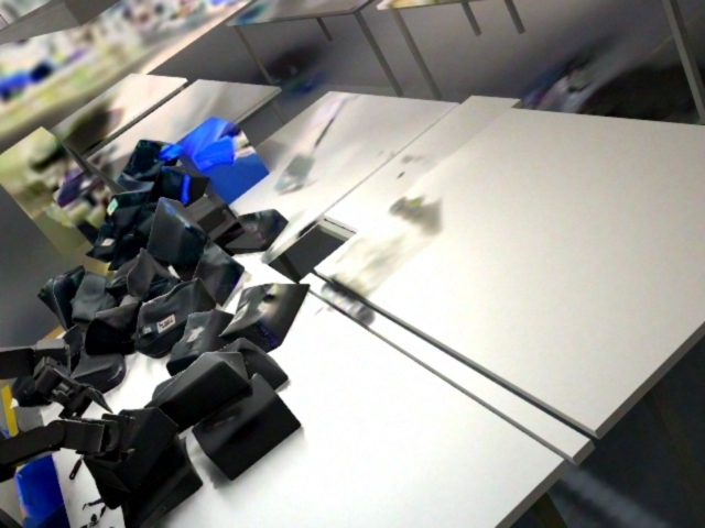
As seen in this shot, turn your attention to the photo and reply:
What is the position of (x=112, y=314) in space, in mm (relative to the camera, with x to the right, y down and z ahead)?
(-882, 185, 2794)

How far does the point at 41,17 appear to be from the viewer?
4.525 feet

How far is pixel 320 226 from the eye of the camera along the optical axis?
9.632ft

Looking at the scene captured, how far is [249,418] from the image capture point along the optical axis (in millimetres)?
1878

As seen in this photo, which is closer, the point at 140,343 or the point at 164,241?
the point at 140,343

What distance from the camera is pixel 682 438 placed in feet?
5.50

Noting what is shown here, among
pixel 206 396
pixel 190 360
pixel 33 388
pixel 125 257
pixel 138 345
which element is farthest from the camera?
pixel 125 257

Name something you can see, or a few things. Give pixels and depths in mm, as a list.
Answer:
- black package [258,326]: 2292 mm

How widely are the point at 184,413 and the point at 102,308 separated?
1.20 m

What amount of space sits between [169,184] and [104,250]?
0.41 meters

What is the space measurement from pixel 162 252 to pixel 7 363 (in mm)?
812

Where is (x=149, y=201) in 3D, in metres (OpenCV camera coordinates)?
(-0.917, -0.281, 3.421)

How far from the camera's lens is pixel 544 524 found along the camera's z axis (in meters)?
1.54

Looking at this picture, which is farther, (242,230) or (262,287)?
(242,230)

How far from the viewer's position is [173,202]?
3.11 meters

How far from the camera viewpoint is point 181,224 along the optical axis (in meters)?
2.85

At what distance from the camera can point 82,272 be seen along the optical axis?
3.25 m

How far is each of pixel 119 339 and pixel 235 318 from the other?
0.56 meters
